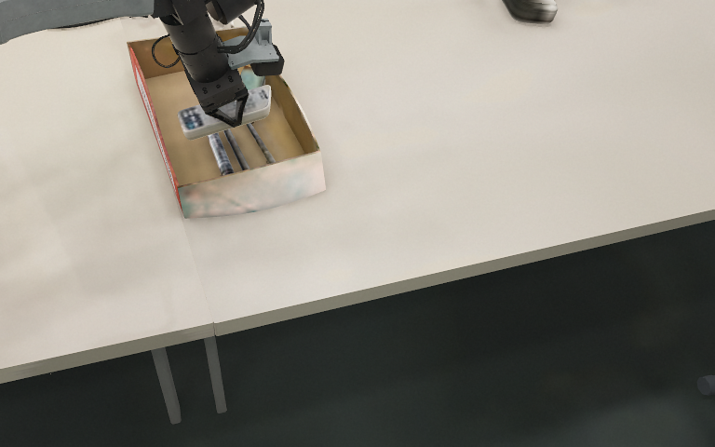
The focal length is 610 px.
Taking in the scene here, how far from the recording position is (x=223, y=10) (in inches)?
30.01

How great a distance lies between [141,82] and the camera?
0.993 m

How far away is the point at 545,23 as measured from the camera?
1.326 meters

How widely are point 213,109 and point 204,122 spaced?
0.205 feet

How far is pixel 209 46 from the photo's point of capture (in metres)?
0.782

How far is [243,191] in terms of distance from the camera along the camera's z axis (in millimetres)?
907

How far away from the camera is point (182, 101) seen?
105.3 cm

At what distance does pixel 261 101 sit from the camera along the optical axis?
0.927m

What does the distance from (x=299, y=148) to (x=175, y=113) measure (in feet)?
0.728

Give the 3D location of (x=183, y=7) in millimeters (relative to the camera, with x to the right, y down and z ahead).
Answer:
(-201, -250, 702)

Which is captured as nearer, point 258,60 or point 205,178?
point 258,60

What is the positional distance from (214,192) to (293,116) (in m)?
0.212

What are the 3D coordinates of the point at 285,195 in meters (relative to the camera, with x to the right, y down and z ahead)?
(-0.112, -0.044, 0.942)

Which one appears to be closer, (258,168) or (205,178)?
(258,168)

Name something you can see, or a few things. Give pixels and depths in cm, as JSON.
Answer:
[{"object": "dark grey pencil", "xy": [231, 140], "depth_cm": 99.7}]

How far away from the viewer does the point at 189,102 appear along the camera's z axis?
41.45 inches

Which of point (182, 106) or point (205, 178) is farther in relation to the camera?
point (182, 106)

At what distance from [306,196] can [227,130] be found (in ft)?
0.593
